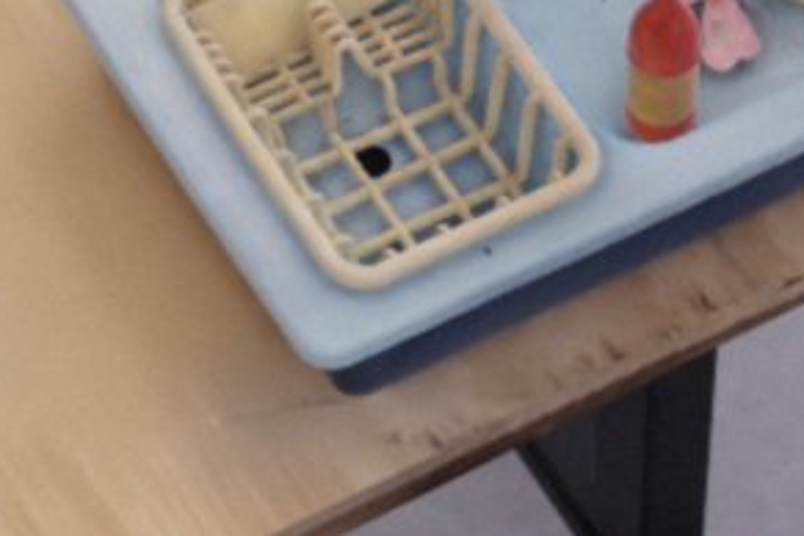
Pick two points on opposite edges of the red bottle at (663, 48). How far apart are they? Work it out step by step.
Real size ≈ 3.3 cm
Opposite edges: (624, 47), (701, 50)
Apparent size = √((701 - 624)² + (50 - 47)²) = 77 px
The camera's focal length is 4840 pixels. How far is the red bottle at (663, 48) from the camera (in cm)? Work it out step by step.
Depth = focal length × real size / apparent size = 4840 × 3.3 / 77 = 207.4 cm
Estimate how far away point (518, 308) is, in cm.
210.7
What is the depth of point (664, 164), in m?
2.08
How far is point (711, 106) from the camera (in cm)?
216.5
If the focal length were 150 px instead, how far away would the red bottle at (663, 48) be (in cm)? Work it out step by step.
Depth = focal length × real size / apparent size = 150 × 3.3 / 77 = 6.4 cm
